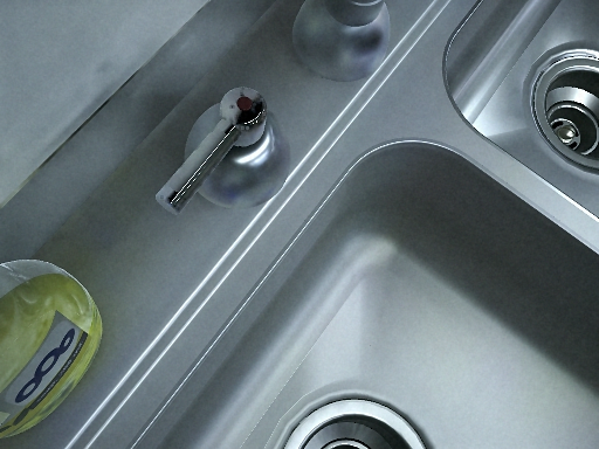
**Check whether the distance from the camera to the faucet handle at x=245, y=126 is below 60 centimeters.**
Yep

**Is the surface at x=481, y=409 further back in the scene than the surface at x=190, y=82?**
Yep

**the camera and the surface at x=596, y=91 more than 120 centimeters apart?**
Nope

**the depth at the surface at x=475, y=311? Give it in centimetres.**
47.3 centimeters

